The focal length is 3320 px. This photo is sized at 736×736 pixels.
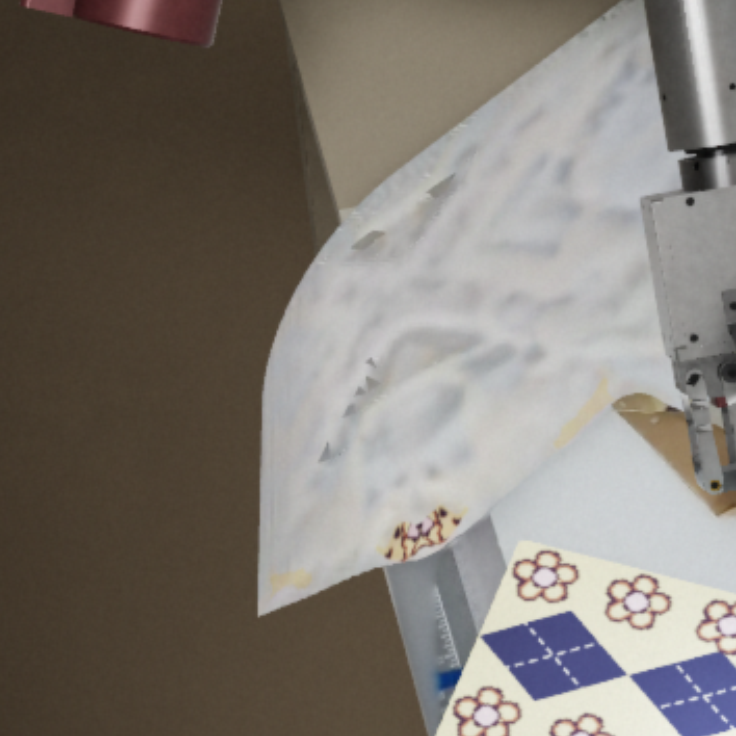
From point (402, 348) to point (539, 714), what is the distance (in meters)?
0.228

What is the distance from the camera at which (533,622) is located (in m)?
1.702

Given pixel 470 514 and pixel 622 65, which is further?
pixel 622 65

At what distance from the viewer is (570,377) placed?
1770 mm

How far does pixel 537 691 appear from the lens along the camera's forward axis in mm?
1676

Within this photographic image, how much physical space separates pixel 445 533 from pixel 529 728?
0.126 meters

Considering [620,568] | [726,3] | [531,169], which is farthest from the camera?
[531,169]

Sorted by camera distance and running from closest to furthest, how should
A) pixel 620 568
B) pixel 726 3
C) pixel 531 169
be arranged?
pixel 726 3 → pixel 620 568 → pixel 531 169

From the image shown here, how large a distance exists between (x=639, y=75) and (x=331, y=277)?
0.748 feet

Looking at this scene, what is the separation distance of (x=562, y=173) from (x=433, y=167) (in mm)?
72

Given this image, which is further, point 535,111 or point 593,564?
point 535,111

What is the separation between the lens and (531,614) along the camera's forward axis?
1.706m

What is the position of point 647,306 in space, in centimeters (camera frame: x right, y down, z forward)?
(15.0, -3.3, 178.5)

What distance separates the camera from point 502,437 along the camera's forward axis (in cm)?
174.3

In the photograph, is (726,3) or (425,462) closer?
(726,3)

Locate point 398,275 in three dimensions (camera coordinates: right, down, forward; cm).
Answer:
(1.6, -5.0, 179.8)

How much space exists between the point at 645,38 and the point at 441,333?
0.797 ft

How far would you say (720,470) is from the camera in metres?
1.637

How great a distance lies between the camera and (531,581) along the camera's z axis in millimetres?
1719

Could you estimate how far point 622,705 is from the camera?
1.666 metres

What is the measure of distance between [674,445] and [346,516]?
0.594ft

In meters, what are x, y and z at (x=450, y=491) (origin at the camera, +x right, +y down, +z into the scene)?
(0.043, 0.064, 1.721)

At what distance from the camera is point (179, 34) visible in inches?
65.48
